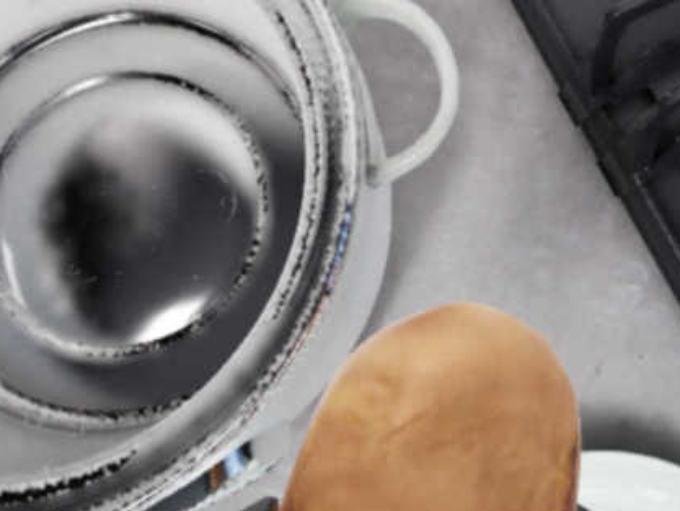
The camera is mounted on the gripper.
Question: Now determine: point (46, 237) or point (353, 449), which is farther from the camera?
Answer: Point (46, 237).

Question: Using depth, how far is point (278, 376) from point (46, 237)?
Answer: 16.6 centimeters.

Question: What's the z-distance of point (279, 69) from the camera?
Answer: 27.4 centimeters.

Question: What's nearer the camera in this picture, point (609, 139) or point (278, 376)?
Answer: Point (278, 376).

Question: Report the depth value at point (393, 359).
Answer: 10.0 centimeters.

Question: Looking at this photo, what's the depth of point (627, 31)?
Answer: 29.8 centimeters.

